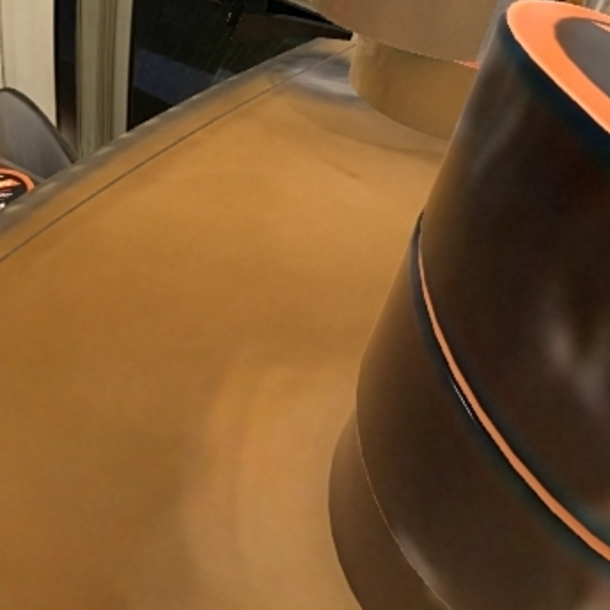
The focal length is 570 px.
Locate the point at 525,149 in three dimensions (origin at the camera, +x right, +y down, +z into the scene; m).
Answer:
(0.028, -0.020, 0.067)

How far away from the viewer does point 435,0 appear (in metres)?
0.265

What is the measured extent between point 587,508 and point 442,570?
0.131 ft

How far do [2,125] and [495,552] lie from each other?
898 mm

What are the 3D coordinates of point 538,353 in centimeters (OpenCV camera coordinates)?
(3.0, 0.6, 6.9)

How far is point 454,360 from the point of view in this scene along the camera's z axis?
0.086 m

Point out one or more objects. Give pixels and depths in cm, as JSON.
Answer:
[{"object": "silver tape roll", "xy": [415, 16], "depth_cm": 27.3}]

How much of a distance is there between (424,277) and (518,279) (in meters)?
0.028

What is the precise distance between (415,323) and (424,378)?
10 millimetres

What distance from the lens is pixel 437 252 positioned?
93 millimetres

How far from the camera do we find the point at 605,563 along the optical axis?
0.068 metres

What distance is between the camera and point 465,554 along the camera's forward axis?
90mm

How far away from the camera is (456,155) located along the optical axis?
3.59 inches

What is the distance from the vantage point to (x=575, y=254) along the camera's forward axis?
0.199 feet

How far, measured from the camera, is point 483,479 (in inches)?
3.20
